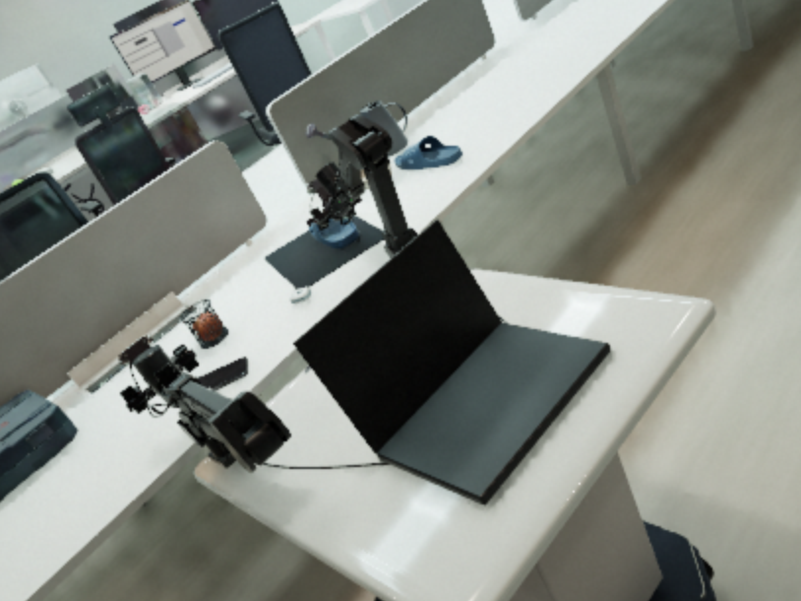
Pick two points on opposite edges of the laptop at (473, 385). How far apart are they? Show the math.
Physical size ≈ 40.9 cm
Endpoints: (355, 289), (539, 439)
Size in pixels = √((539 - 355)² + (439 - 289)²) = 237 px
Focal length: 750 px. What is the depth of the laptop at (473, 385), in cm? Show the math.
Distance = focal length · physical size / size in pixels = 750 · 40.9 / 237 = 129.4 cm
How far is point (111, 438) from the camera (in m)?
1.78
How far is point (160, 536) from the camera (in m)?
2.64
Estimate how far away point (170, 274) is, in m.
2.27
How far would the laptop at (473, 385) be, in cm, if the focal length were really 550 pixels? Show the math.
Distance = focal length · physical size / size in pixels = 550 · 40.9 / 237 = 94.9 cm
